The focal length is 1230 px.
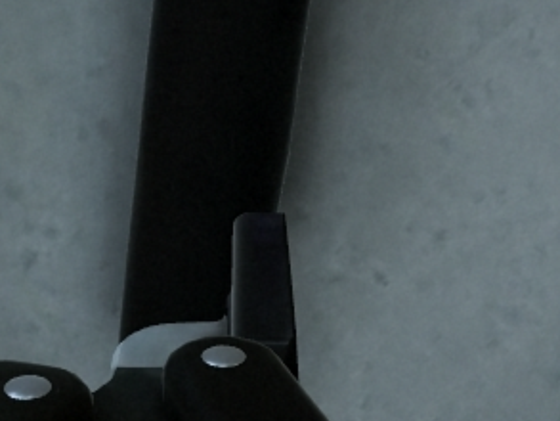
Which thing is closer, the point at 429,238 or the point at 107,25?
the point at 107,25

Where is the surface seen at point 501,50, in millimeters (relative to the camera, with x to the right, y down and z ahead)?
(42, -30, 232)

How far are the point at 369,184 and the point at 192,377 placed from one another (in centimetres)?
12.9

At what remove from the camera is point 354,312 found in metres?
0.250

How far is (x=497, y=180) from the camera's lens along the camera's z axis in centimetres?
24.1

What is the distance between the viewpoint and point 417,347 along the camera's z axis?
254 mm

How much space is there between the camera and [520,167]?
0.241 meters

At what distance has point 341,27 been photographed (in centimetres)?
22.8

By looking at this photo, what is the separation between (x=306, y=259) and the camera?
244 mm

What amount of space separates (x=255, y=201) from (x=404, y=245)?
0.039 m

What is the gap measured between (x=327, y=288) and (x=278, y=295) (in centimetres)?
11.1

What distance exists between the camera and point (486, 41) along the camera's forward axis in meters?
0.231

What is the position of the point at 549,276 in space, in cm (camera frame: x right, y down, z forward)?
(5.5, 1.3, 25.0)

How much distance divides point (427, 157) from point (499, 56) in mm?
24

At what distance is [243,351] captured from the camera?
120 mm

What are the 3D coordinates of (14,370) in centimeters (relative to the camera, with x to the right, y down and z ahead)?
(-2.5, 1.5, 11.6)

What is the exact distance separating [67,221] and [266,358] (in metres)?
0.126

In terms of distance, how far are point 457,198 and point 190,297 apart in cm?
5.7

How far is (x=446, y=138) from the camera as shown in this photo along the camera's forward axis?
23.7 centimetres
